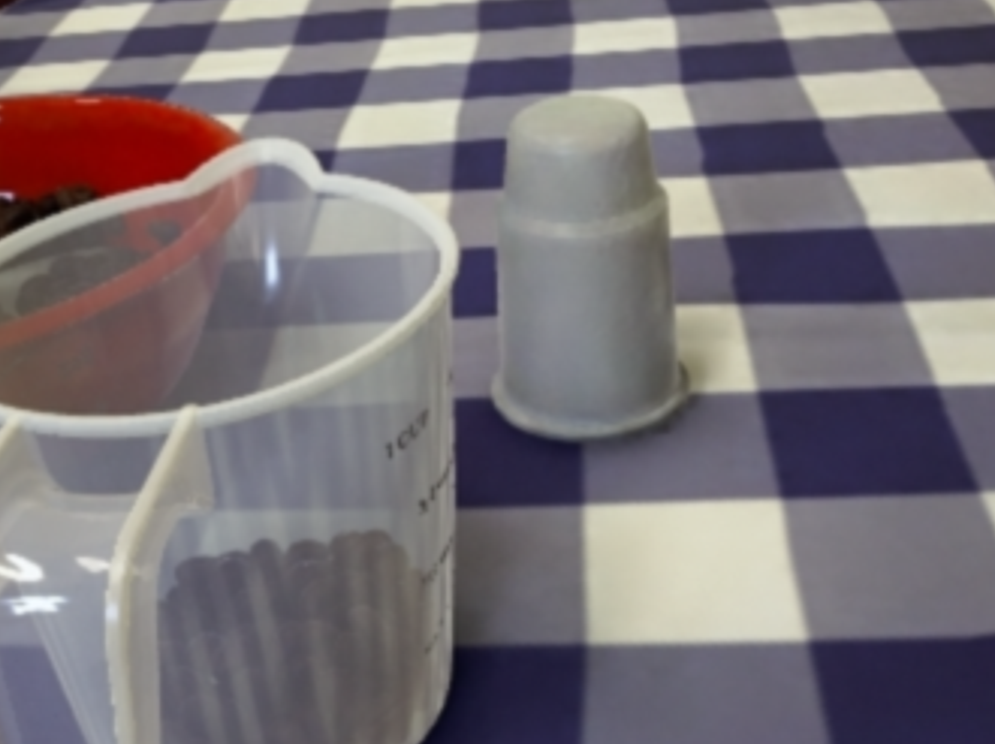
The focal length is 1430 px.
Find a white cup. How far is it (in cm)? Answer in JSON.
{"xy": [571, 206], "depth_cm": 30.0}
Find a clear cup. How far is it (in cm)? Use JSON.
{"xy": [131, 576], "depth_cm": 16.1}
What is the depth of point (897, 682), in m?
0.248
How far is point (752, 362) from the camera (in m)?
0.346
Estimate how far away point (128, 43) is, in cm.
64.7
